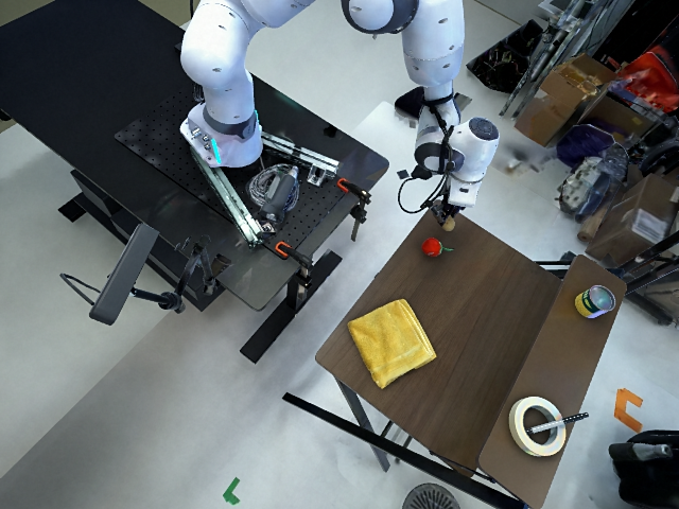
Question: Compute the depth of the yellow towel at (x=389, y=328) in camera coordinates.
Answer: 105 centimetres, roughly.

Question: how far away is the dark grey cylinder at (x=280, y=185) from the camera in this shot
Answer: Around 107 centimetres.

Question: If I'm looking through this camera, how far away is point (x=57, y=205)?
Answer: I'd say 188 centimetres.

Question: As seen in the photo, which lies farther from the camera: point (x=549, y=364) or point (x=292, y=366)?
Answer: Farther: point (x=292, y=366)

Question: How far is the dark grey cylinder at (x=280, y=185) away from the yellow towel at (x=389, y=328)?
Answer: About 46 centimetres apart.

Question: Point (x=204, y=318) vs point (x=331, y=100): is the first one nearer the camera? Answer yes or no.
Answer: Yes

